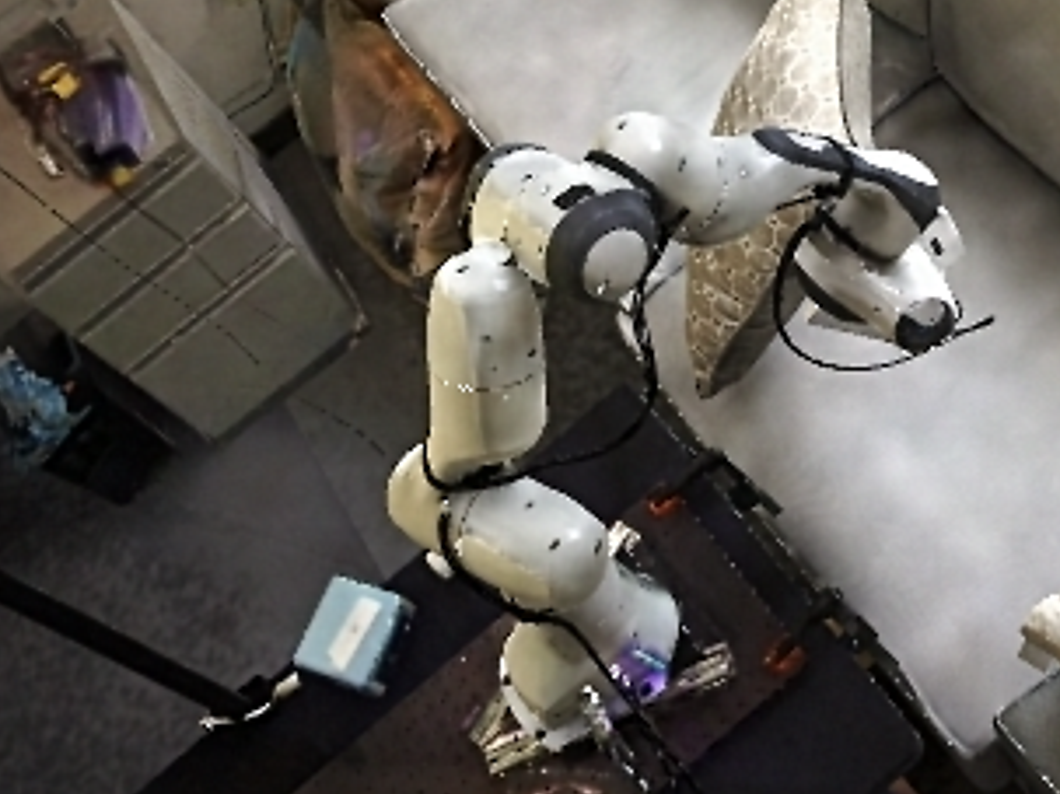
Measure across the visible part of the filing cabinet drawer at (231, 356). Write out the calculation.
Physical size ≈ 37.3 cm
Opposite edges: (170, 405), (326, 283)
Size in the image = √((326 − 170)² + (405 − 283)²) = 198 px
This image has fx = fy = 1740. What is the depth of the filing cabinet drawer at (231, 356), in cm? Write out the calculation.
Distance = focal length × physical size ÷ size in the image = 1740 × 37.3 ÷ 198 = 327.8 cm
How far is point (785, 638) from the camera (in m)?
1.940
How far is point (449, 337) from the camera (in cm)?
159.2
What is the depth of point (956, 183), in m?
2.593
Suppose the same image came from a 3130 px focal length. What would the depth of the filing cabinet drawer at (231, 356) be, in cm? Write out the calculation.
Distance = focal length × physical size ÷ size in the image = 3130 × 37.3 ÷ 198 = 589.6 cm
